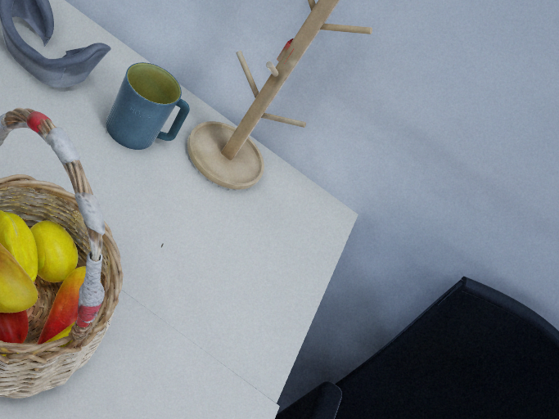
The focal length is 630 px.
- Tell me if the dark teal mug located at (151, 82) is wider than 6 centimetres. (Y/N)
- Y.
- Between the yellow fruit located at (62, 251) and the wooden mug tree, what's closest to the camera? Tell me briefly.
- Pretty sure it's the yellow fruit.
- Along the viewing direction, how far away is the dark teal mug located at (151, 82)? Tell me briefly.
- The dark teal mug located at (151, 82) sits about 89.6 centimetres away.
